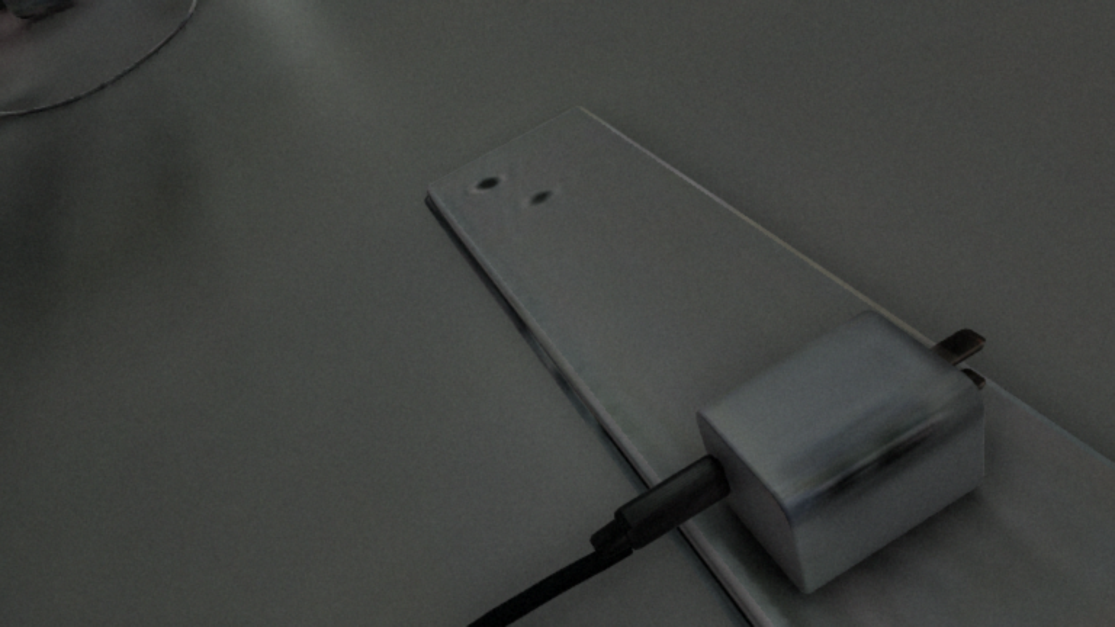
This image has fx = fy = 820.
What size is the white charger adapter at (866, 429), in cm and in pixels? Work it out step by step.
True span ~ 5.7 cm
Opposite edges: (734, 513), (965, 368)
Span in the image = sqrt((965 - 734)**2 + (513 - 368)**2) = 273 px
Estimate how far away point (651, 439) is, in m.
0.22
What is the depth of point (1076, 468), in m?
0.17
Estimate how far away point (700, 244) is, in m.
0.27
